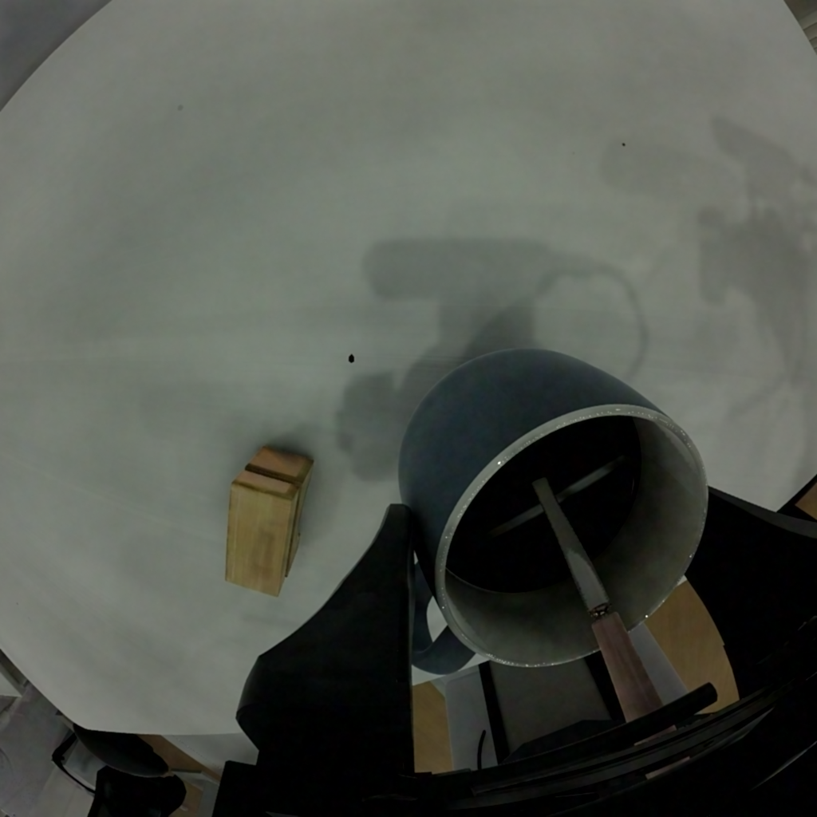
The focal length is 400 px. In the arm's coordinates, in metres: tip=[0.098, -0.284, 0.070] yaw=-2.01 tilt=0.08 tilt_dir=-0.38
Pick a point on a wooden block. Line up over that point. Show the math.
Wooden block: pixel (259, 551)
Going straight down, the gripper lands at: (541, 495)
Offset right in the picture ≈ -0.115 m
Offset up in the picture ≈ -0.047 m
Picture right, in the arm's axes = (cos(yaw), sin(yaw)) = (cos(-2.01), sin(-2.01)) = (-0.425, -0.905)
Picture up, in the arm's axes = (-sin(yaw), cos(yaw)) = (0.905, -0.425)
Move = offset right * picture right + offset up * picture up = -0.115 * (-0.425, -0.905) + (-0.047) * (0.905, -0.425) = (0.006, 0.124) m
Target = tip + move = (0.098, -0.284) + (0.006, 0.124) = (0.104, -0.160) m
Length of the move = sqrt(0.006^2 + 0.124^2) = 0.124 m
Lined up already (within 0.02 m)? 0.124 >= 0.02, so no
